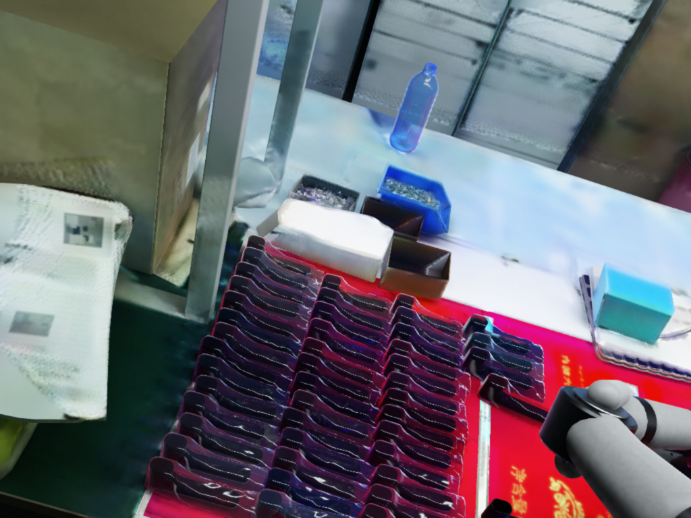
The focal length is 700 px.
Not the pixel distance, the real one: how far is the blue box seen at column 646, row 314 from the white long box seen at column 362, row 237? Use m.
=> 0.60
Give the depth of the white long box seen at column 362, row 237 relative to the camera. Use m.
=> 1.39
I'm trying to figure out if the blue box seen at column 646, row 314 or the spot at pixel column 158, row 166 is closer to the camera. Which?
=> spot at pixel column 158, row 166
